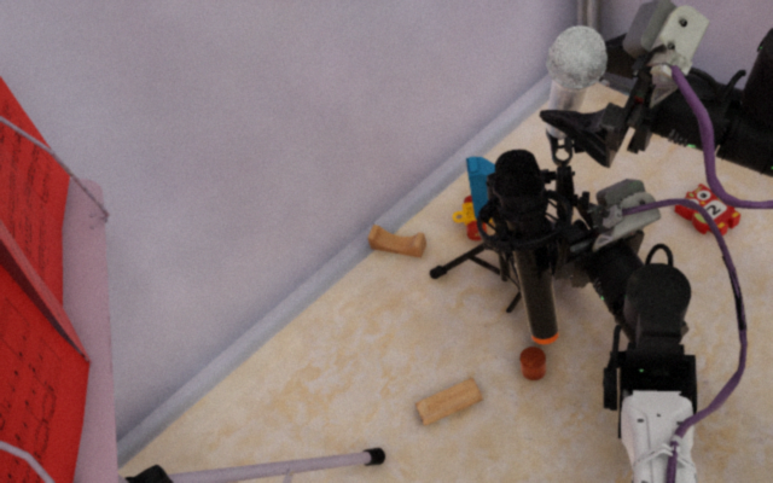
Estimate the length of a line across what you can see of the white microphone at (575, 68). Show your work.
Actual size: about 4.9 cm
Opposite edges: (546, 66), (604, 70)
Size in pixels = sqrt((604 - 546)^2 + (70 - 66)^2) = 58 px
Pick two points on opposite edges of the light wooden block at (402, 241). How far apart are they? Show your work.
Actual size: about 8.1 cm
Opposite edges: (368, 236), (426, 246)
Size in pixels = sqrt((426 - 368)^2 + (246 - 236)^2) = 59 px
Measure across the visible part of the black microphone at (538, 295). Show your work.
Actual size: about 3.4 cm
Opposite edges: (523, 299), (554, 293)
Size in pixels = sqrt((554 - 523)^2 + (299 - 293)^2) = 32 px
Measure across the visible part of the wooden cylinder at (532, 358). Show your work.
Actual size: about 4.0 cm
Opposite edges: (532, 346), (532, 380)
Size in pixels = 380 - 346 = 34 px
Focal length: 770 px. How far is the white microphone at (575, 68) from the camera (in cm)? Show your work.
Distance = focal length * actual size / size in pixels = 770 * 4.9 / 58 = 65.1 cm
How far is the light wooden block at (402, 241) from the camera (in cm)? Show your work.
Distance = focal length * actual size / size in pixels = 770 * 8.1 / 59 = 105.7 cm
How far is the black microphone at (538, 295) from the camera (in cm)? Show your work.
Distance = focal length * actual size / size in pixels = 770 * 3.4 / 32 = 81.8 cm
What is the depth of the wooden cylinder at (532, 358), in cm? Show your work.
Distance = focal length * actual size / size in pixels = 770 * 4.0 / 34 = 90.6 cm
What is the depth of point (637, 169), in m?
1.08
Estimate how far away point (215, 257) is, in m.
0.93
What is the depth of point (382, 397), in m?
0.93
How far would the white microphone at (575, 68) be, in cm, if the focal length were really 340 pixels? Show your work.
Distance = focal length * actual size / size in pixels = 340 * 4.9 / 58 = 28.7 cm
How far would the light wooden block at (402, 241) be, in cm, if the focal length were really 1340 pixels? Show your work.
Distance = focal length * actual size / size in pixels = 1340 * 8.1 / 59 = 184.0 cm
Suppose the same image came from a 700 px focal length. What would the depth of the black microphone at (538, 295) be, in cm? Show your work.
Distance = focal length * actual size / size in pixels = 700 * 3.4 / 32 = 74.4 cm
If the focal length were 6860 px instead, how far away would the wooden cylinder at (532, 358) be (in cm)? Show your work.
Distance = focal length * actual size / size in pixels = 6860 * 4.0 / 34 = 807.1 cm
